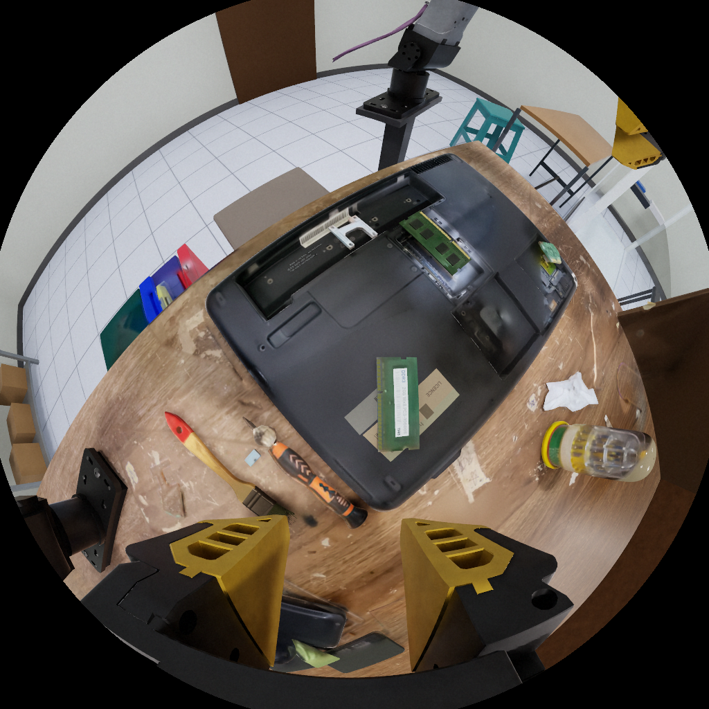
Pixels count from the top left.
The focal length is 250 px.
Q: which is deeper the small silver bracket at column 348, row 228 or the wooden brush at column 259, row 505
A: the small silver bracket
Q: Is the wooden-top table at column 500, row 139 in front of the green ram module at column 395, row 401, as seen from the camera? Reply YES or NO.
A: NO
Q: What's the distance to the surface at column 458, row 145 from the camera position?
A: 28.2cm
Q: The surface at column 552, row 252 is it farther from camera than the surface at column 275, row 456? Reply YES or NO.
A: YES
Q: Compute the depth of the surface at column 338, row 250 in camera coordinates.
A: 21.7cm
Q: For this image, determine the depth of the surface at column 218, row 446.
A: 19.5cm
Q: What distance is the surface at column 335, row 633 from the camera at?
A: 15.0cm
